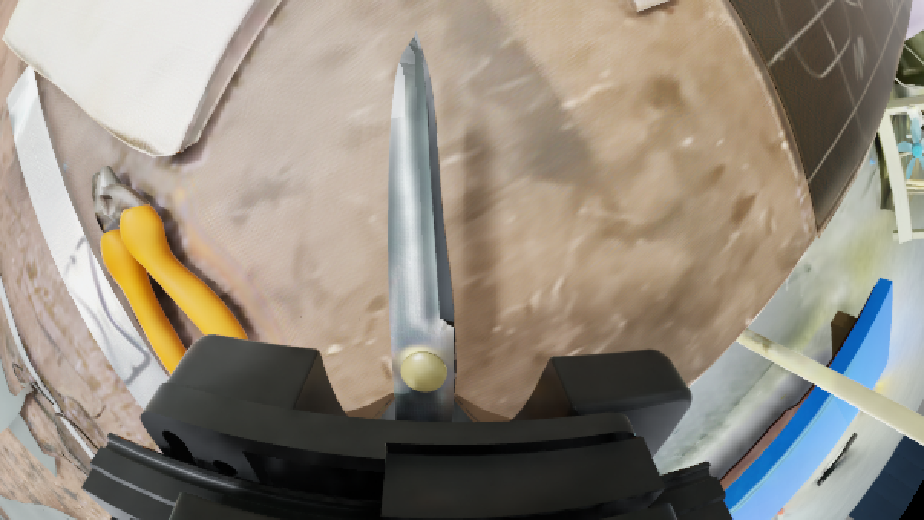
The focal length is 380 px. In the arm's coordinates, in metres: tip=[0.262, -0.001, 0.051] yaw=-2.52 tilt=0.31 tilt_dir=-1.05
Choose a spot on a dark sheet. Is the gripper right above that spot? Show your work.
Dark sheet: at (828, 74)
Spot straight below the gripper: (420, 353)
Error right in the picture ≈ 0.350 m
Error up in the picture ≈ 0.217 m
Picture right, in the arm's axes = (cos(yaw), sin(yaw)) = (cos(-2.52), sin(-2.52)) = (-0.813, -0.582)
Picture up, in the arm's axes = (-sin(yaw), cos(yaw)) = (0.582, -0.813)
Move = error right × picture right + error up × picture up = 0.350 × (-0.813, -0.582) + 0.217 × (0.582, -0.813) = (-0.158, -0.380) m
Target = tip + move = (0.262, -0.001) + (-0.158, -0.380) = (0.104, -0.381) m
Distance to move = √((-0.158)² + (-0.380)²) = 0.412 m
Lined up (within 0.02 m)? 0.412 ≥ 0.02, so no
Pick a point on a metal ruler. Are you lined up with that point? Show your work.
Metal ruler: at (62, 224)
Spot straight below the gripper: (420, 353)
Error right in the picture ≈ -0.250 m
Error up in the picture ≈ 0.058 m
Picture right, in the arm's axes = (cos(yaw), sin(yaw)) = (cos(-2.52), sin(-2.52)) = (-0.813, -0.582)
Picture up, in the arm's axes = (-sin(yaw), cos(yaw)) = (0.582, -0.813)
Move = error right × picture right + error up × picture up = -0.250 × (-0.813, -0.582) + 0.058 × (0.582, -0.813) = (0.237, 0.098) m
Target = tip + move = (0.262, -0.001) + (0.237, 0.098) = (0.499, 0.097) m
Distance to move = √(0.237² + 0.098²) = 0.256 m
Lined up (within 0.02 m)? 0.256 ≥ 0.02, so no
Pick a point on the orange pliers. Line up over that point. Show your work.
Orange pliers: at (141, 252)
Spot straight below the gripper: (420, 353)
Error right in the picture ≈ -0.152 m
Error up in the picture ≈ 0.051 m
Picture right, in the arm's axes = (cos(yaw), sin(yaw)) = (cos(-2.52), sin(-2.52)) = (-0.813, -0.582)
Picture up, in the arm's axes = (-sin(yaw), cos(yaw)) = (0.582, -0.813)
Move = error right × picture right + error up × picture up = -0.152 × (-0.813, -0.582) + 0.051 × (0.582, -0.813) = (0.153, 0.047) m
Target = tip + move = (0.262, -0.001) + (0.153, 0.047) = (0.415, 0.046) m
Distance to move = √(0.153² + 0.047²) = 0.160 m
Lined up before moving (within 0.02 m)? 0.160 ≥ 0.02, so no
